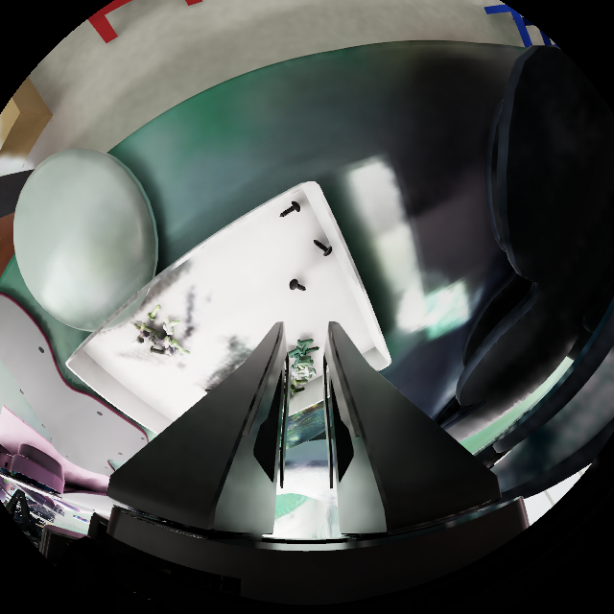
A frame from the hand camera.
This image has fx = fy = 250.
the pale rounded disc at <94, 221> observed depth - 2.7 inches
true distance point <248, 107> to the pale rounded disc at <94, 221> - 3.0 inches
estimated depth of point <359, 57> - 2.7 inches
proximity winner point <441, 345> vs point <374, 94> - point <374, 94>
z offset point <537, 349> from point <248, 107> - 2.8 inches
